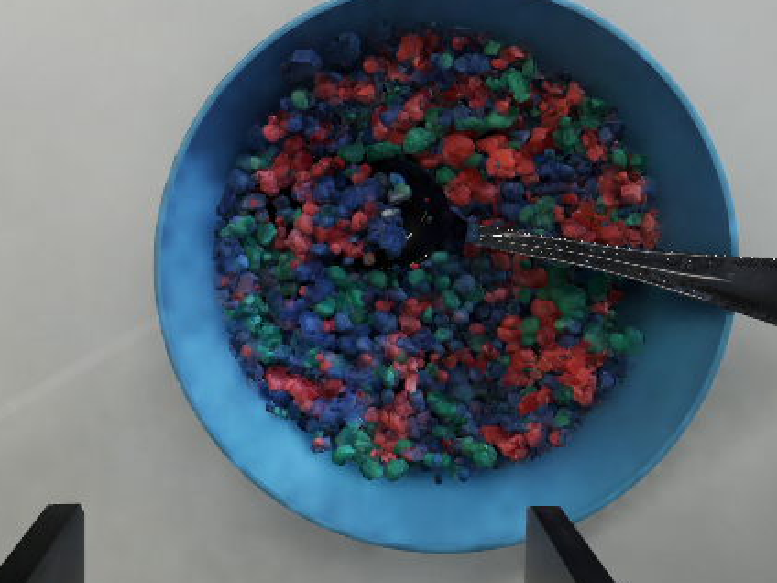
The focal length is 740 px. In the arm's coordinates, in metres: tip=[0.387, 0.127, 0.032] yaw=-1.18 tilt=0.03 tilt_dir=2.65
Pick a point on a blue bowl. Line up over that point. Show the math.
Blue bowl: at (691, 198)
Spot straight below the gripper: (312, 380)
Error right in the picture: about 0.120 m
Error up in the picture: about 0.065 m
Picture right, in the arm's axes = (cos(yaw), sin(yaw)) = (cos(-1.18), sin(-1.18)) = (0.381, -0.925)
Picture up, in the arm's axes = (-sin(yaw), cos(yaw)) = (0.925, 0.381)
Move = error right * picture right + error up * picture up = 0.120 * (0.381, -0.925) + 0.065 * (0.925, 0.381) = (0.106, -0.086) m
New position = tip + move = (0.387, 0.127) + (0.106, -0.086) = (0.493, 0.041) m
Length of the move = sqrt(0.106^2 + (-0.086)^2) = 0.136 m
Already lined up (within 0.02 m)? 0.136 >= 0.02, so no
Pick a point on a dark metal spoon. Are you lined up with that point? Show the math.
Dark metal spoon: at (717, 279)
Spot straight below the gripper: (312, 380)
Error right in the picture: about 0.121 m
Error up in the picture: about 0.042 m
Picture right, in the arm's axes = (cos(yaw), sin(yaw)) = (cos(-1.18), sin(-1.18)) = (0.381, -0.925)
Picture up, in the arm's axes = (-sin(yaw), cos(yaw)) = (0.925, 0.381)
Move = error right * picture right + error up * picture up = 0.121 * (0.381, -0.925) + 0.042 * (0.925, 0.381) = (0.085, -0.096) m
New position = tip + move = (0.387, 0.127) + (0.085, -0.096) = (0.472, 0.031) m
Length of the move = sqrt(0.085^2 + (-0.096)^2) = 0.128 m
Lined up (within 0.02 m)? 0.128 >= 0.02, so no
